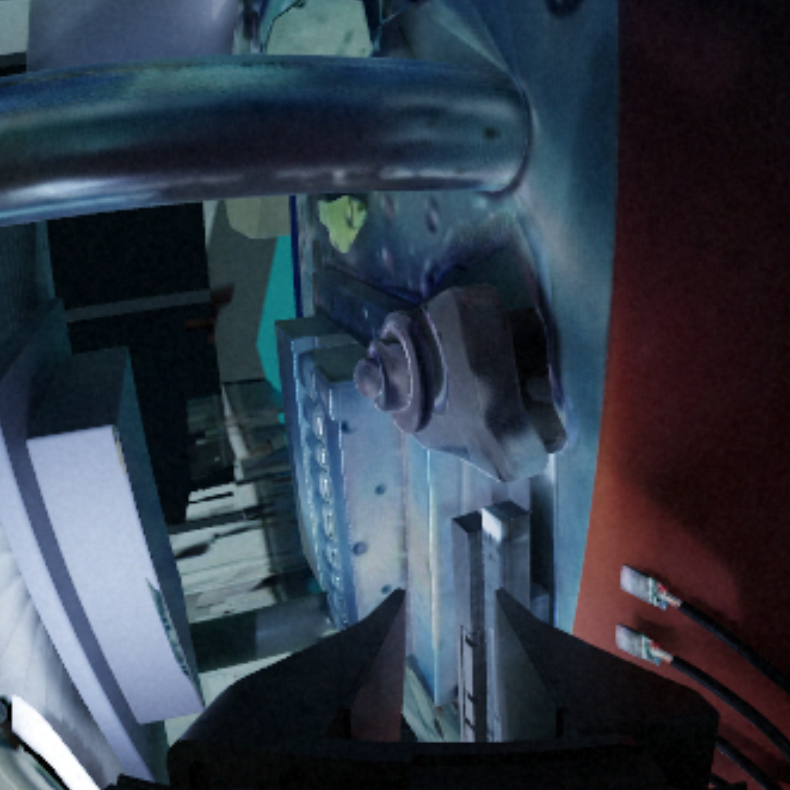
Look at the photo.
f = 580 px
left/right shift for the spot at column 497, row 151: right: 1.5 centimetres
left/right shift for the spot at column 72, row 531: left: 15.6 centimetres
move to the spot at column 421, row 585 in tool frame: left: 1.3 centimetres, then down: 3.0 centimetres, then forward: 14.2 centimetres
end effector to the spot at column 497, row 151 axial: 1.8 centimetres
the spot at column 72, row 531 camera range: 20.2 centimetres
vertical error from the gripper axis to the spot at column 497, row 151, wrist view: up: 13.3 centimetres
